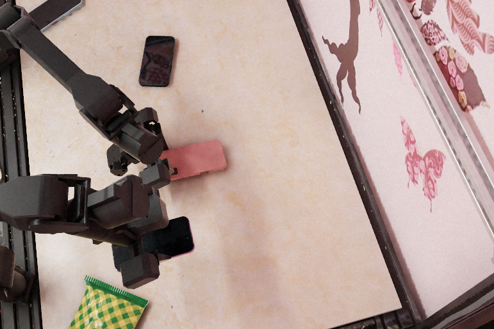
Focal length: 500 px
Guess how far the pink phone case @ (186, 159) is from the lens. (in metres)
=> 1.121 m.
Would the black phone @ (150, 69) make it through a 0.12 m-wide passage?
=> Yes.
